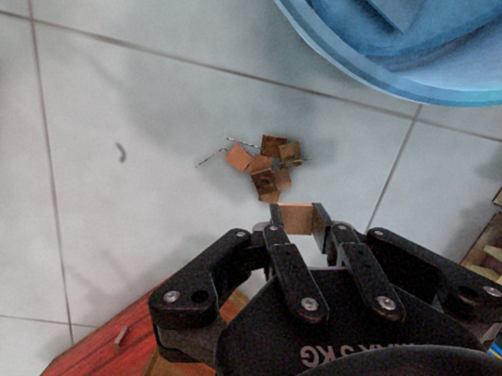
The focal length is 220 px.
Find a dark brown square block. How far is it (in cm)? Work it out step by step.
Location: (263, 188)
Edges: (260, 170), (268, 192)
Apparent size = √((268 − 260)² + (192 − 170)²) = 23 px
Real size ≈ 2.9 cm
Distance from the camera = focal length × real size ÷ apparent size = 220 × 2.9 ÷ 23 = 27.7 cm
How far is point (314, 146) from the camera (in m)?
0.264
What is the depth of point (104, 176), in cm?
26.8
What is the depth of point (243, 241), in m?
0.112
